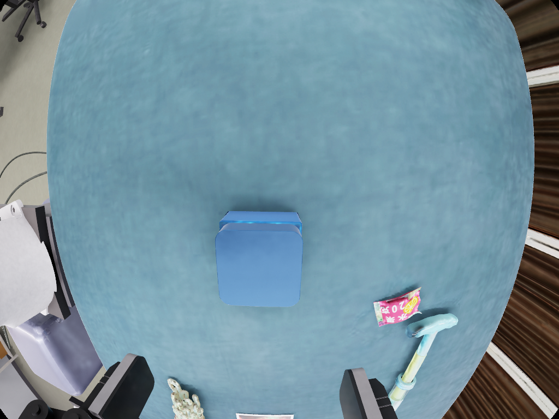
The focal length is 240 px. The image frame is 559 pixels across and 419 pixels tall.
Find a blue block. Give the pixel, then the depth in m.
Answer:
[265, 271], 0.162 m

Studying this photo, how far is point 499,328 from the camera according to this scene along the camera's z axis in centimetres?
58.8

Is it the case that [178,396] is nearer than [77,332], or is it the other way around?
[178,396]

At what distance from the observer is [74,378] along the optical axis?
0.886 ft

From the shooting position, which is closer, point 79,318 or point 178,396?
point 178,396

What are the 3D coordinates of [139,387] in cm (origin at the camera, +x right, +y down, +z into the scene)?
(-5.9, 7.5, 6.7)

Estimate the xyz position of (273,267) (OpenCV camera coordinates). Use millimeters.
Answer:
(-4, 40, 161)

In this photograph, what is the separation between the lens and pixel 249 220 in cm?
17.8

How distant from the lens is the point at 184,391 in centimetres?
24.8

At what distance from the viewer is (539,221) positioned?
41.7 cm

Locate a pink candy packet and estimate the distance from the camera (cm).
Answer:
(396,315), 22.3 cm

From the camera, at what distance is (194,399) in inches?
9.62

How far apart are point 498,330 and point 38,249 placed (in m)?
1.377

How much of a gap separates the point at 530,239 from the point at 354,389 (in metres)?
0.883

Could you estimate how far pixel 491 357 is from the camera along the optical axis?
585mm

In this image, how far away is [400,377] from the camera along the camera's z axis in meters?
0.253

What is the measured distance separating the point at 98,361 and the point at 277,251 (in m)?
0.588

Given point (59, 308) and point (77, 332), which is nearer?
point (59, 308)

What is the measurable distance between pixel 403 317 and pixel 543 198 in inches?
27.57
